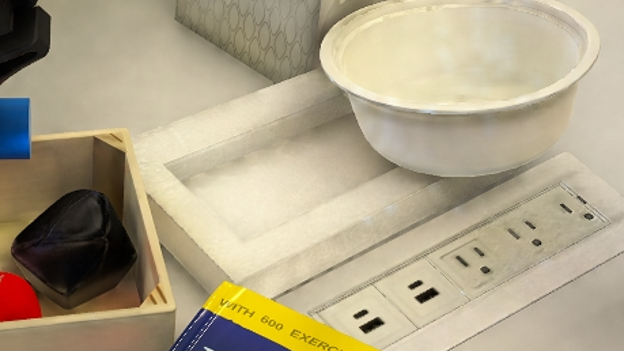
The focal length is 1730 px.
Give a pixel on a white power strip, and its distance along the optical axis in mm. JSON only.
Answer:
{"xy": [552, 218], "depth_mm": 971}

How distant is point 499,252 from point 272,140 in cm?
14.2

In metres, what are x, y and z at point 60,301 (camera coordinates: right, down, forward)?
(-0.128, 0.064, 0.872)

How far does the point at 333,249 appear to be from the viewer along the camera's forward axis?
36.08 inches

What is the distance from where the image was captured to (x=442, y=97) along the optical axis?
1010 mm

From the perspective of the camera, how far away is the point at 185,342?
32.02 inches

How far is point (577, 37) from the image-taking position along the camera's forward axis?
3.143ft

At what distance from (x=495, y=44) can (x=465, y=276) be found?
15.6 cm

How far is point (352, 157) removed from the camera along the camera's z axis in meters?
0.977

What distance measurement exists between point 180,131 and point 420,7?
16.4 centimetres

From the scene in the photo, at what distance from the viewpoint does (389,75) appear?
3.298 feet

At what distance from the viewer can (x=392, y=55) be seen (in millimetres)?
1005

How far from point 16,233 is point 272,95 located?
170 mm

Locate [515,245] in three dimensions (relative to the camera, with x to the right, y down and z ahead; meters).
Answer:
(0.112, 0.038, 0.952)

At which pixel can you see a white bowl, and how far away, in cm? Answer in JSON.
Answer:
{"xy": [488, 83], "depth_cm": 101.5}

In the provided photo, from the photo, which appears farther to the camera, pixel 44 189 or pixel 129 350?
pixel 44 189

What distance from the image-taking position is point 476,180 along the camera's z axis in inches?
38.31

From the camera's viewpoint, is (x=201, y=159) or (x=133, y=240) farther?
(x=201, y=159)

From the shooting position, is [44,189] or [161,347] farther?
[44,189]
